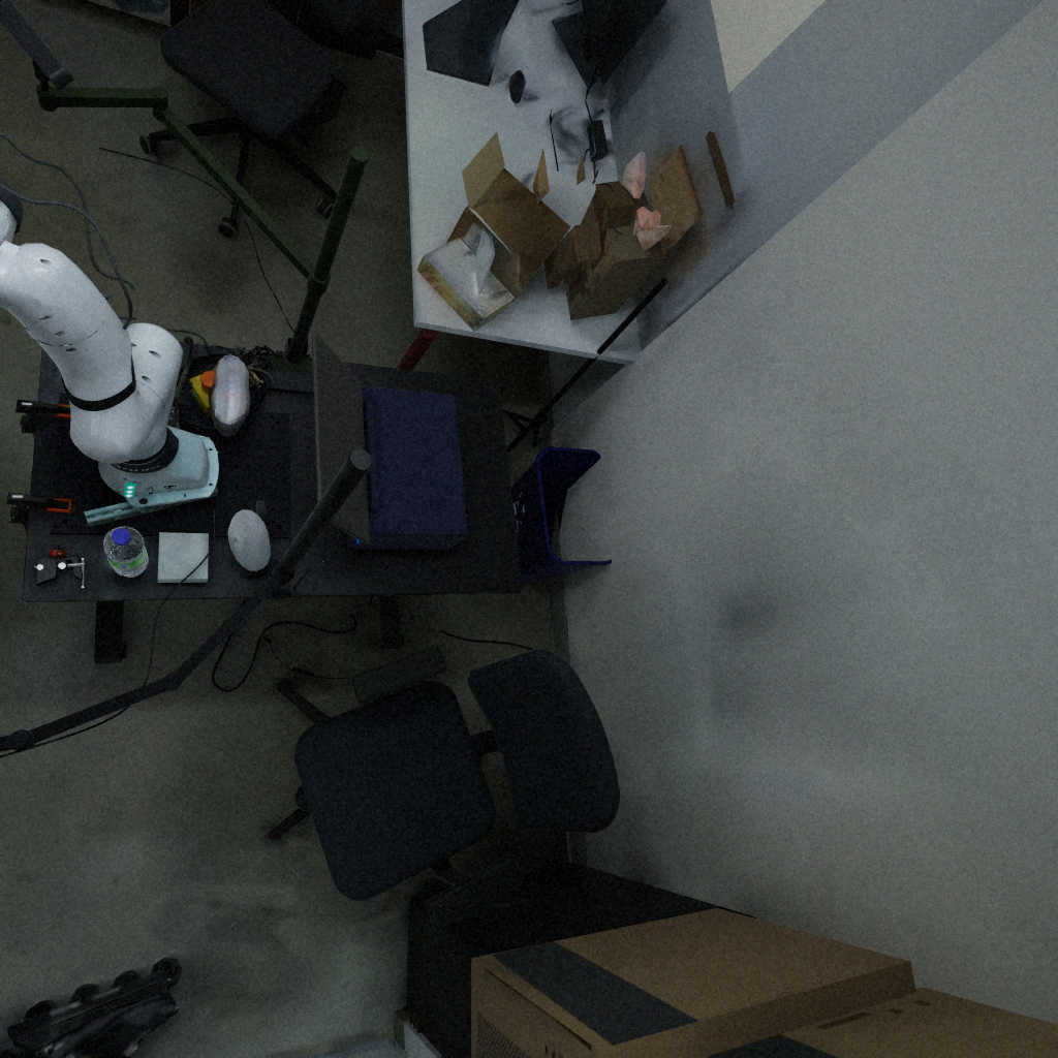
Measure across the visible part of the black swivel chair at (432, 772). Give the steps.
Physical size ≈ 61.8 cm
Edge pixels: (408, 655), (463, 917)
Size in the image = √((463 − 408)² + (917 − 655)²) = 268 px
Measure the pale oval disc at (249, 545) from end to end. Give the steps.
Physical size ≈ 13.2 cm
Edge pixels: (245, 509), (253, 571)
Size in the image = √((253 − 245)² + (571 − 509)²) = 63 px
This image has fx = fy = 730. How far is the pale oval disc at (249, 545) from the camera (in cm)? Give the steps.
Distance from the camera = focal length × physical size ÷ size in the image = 730 × 13.2 ÷ 63 = 153.0 cm
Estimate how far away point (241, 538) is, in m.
1.480
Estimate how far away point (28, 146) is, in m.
2.461
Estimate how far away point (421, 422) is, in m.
1.720
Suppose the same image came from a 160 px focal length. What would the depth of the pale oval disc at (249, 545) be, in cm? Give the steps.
Distance from the camera = focal length × physical size ÷ size in the image = 160 × 13.2 ÷ 63 = 33.5 cm
